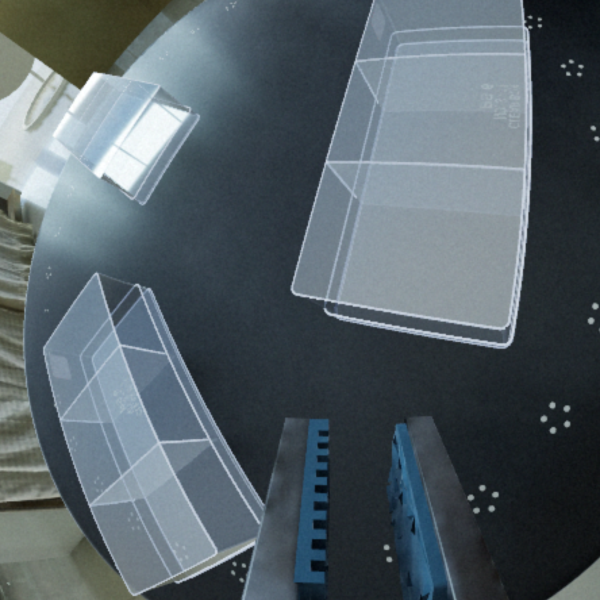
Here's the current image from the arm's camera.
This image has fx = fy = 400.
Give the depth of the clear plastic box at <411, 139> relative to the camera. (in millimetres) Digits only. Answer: 168
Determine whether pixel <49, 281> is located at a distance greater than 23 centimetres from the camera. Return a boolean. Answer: true
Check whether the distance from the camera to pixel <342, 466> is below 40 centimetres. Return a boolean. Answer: true
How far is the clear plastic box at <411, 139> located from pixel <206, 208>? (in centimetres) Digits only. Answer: 18.3
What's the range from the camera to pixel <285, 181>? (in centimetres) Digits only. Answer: 26.8
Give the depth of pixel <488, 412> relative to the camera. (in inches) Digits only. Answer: 6.9
